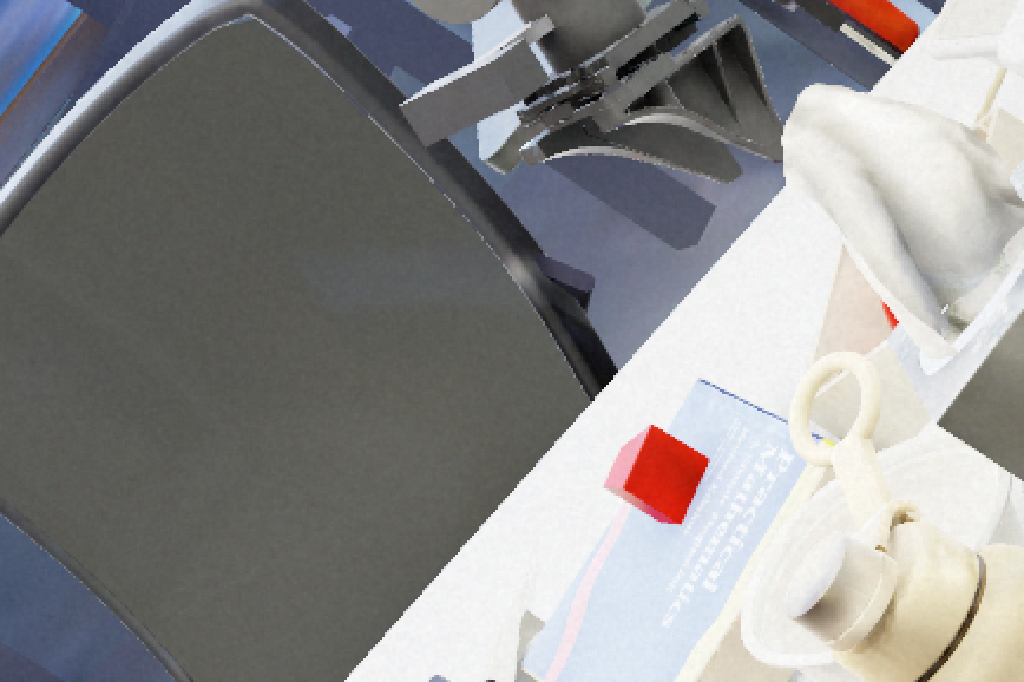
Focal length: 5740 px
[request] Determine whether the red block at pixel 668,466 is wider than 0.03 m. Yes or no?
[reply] yes
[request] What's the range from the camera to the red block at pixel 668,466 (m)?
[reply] 3.00 m
